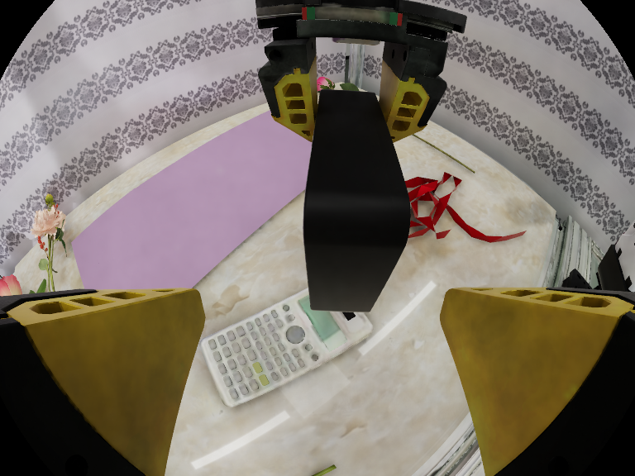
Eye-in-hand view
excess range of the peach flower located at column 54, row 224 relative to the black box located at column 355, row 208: 16.4 centimeters
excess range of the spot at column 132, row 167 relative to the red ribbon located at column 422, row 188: 7.7 centimeters
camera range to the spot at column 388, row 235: 9.0 centimeters
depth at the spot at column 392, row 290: 27.0 centimeters
